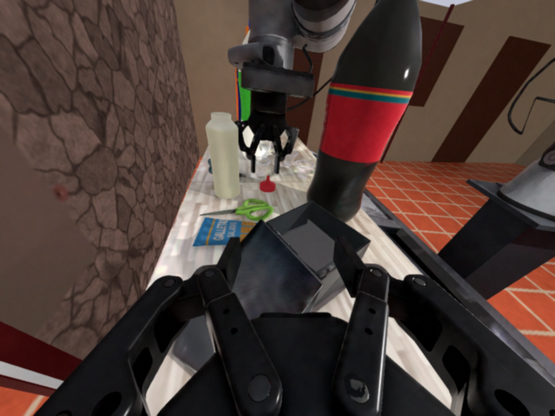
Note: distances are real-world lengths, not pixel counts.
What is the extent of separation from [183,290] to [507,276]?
904mm

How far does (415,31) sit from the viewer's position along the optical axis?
190 millimetres

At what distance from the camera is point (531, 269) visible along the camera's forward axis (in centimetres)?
52.7

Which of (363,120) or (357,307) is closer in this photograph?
(357,307)

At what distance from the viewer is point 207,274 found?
3.59 inches

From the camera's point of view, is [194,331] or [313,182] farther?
[313,182]

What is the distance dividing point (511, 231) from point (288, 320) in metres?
0.756

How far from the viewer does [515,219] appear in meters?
0.483

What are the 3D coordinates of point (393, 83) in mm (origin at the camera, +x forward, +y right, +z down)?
(201, 130, -140)

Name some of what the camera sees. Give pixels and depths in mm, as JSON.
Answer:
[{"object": "green handled scissors", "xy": [244, 210], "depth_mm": 345}, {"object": "dark cola bottle", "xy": [369, 120], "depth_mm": 225}, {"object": "cream squeeze bottle", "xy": [229, 181], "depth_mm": 362}]

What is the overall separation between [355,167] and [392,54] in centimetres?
12.8

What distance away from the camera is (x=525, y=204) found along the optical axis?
43.9 cm

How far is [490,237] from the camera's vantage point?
536 mm

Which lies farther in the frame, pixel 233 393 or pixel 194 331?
pixel 194 331

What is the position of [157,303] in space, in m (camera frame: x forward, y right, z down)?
(0.076, -0.051, 0.041)

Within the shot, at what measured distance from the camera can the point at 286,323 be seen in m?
0.070

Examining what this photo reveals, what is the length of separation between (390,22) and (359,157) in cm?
13.9

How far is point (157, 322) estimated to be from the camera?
0.086 meters
